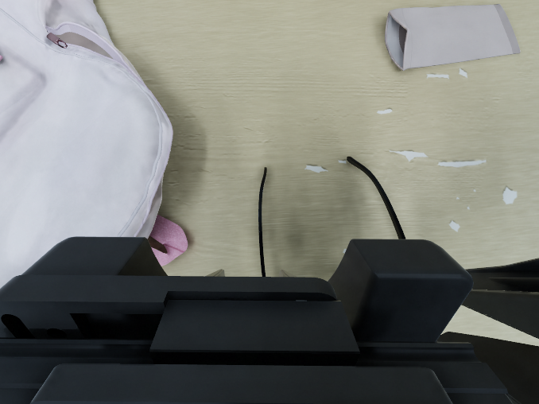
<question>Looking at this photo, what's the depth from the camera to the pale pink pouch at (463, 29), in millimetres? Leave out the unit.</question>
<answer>294</answer>
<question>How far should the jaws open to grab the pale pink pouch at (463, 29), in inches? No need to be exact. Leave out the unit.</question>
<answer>3</answer>
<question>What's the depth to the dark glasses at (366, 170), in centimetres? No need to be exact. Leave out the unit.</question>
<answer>25</answer>
